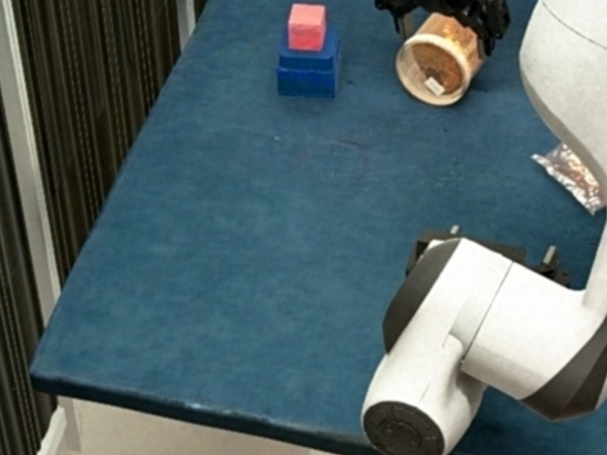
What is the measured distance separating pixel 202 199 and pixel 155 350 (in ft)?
0.716

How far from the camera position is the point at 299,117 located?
202.7 cm

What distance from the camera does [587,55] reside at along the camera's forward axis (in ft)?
4.313

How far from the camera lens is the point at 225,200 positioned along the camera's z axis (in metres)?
1.932

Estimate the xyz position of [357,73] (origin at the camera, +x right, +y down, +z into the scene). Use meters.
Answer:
(0.061, -0.173, 2.080)

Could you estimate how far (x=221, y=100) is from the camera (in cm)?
205.3

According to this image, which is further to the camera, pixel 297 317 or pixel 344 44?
pixel 344 44

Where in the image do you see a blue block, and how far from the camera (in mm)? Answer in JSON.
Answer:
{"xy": [325, 68], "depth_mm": 2025}

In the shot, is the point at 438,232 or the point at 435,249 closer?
the point at 435,249

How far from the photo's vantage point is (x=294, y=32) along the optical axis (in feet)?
6.607

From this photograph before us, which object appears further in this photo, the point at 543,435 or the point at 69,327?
the point at 69,327

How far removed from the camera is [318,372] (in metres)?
1.750

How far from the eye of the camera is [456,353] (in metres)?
1.435

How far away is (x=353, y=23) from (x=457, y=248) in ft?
2.454

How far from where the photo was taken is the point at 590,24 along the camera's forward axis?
1307mm

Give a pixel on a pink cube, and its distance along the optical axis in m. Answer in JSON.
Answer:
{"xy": [312, 36], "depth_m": 2.014}

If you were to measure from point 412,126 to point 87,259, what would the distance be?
390 mm

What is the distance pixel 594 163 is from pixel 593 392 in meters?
0.187

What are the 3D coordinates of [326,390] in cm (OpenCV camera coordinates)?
(2.2, 15.3, 173.3)
